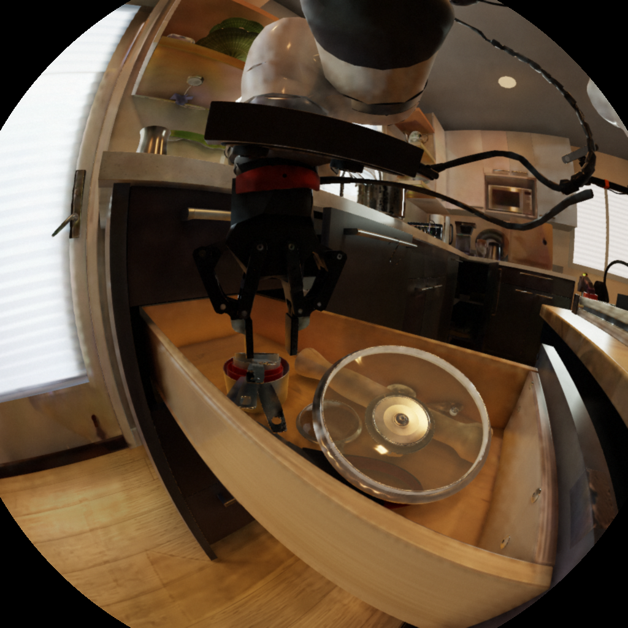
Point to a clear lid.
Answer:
[400,433]

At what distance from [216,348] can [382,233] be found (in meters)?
0.455

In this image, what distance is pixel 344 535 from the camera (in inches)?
3.31

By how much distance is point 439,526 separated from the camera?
12.7cm

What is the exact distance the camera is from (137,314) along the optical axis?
28.0cm

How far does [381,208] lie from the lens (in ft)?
2.167

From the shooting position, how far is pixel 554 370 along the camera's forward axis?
5.81 inches

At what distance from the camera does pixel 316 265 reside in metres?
0.986

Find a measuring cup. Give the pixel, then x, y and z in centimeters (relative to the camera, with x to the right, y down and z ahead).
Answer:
[270,357], at (-5.2, 5.2, 29.0)

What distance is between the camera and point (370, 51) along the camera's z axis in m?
0.088

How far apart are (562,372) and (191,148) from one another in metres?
0.850

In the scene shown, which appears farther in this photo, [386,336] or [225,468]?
[386,336]

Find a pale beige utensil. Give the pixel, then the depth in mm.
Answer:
(311, 367), 345 mm

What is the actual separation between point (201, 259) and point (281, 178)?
0.089 meters

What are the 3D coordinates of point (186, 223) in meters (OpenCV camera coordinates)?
(-0.170, -0.121, 0.291)

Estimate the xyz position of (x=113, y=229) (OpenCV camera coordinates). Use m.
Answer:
(-0.238, -0.101, 0.218)

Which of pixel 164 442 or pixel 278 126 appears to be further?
pixel 164 442

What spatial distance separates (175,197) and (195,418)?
267mm

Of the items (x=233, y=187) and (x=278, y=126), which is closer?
(x=278, y=126)

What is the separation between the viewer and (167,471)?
319 millimetres
